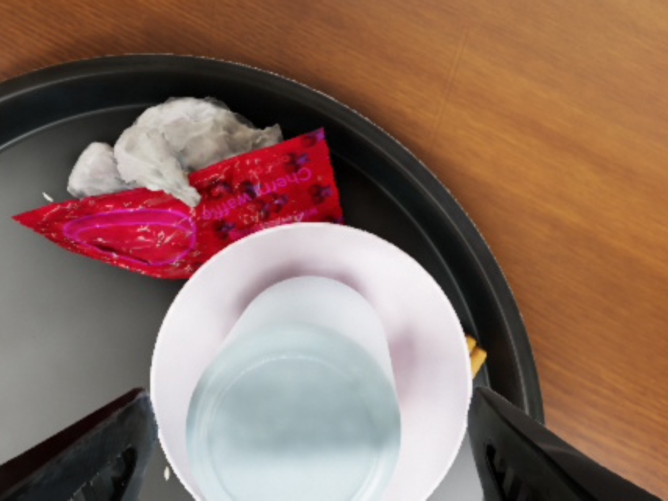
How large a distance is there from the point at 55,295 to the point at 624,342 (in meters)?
0.292

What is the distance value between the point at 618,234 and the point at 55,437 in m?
0.240

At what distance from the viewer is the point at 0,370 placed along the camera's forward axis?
17.8cm

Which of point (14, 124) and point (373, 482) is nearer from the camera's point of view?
point (373, 482)

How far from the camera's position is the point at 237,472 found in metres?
0.091

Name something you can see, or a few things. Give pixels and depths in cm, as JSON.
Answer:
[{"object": "crumpled tissue", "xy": [191, 124], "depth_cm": 16.2}]

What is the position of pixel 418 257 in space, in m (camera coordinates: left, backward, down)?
(-0.043, -0.184, 0.004)

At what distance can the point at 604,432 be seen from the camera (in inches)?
7.34

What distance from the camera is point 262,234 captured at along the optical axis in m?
0.134

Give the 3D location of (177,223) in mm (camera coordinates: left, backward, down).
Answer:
(71, -163, -12)

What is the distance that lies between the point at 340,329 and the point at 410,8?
18.2cm

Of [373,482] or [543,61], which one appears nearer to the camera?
[373,482]

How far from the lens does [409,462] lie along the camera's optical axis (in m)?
0.147

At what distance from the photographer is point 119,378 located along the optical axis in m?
0.179

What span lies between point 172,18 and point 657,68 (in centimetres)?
26.0

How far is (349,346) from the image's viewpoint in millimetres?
94

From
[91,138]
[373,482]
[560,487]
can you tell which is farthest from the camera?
[91,138]

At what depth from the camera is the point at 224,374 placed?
92 mm
